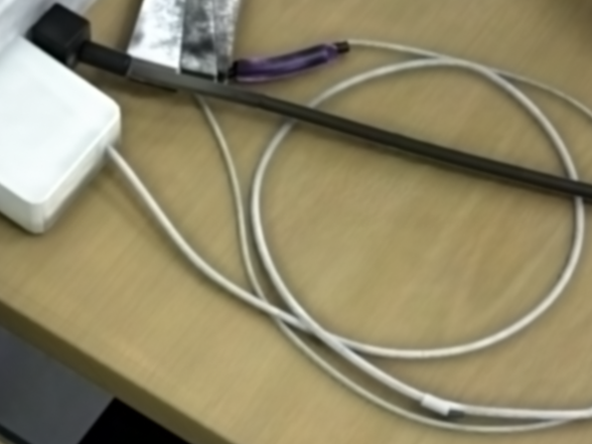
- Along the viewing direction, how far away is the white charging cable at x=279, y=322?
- About 36.6 in.
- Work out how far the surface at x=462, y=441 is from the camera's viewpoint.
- About 35.6 in.
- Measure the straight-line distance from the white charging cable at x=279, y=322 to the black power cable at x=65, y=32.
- About 7.4 in.
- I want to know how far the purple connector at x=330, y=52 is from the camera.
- About 40.1 in.
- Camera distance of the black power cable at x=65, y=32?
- About 38.4 in.
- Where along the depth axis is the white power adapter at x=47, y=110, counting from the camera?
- About 37.7 in.
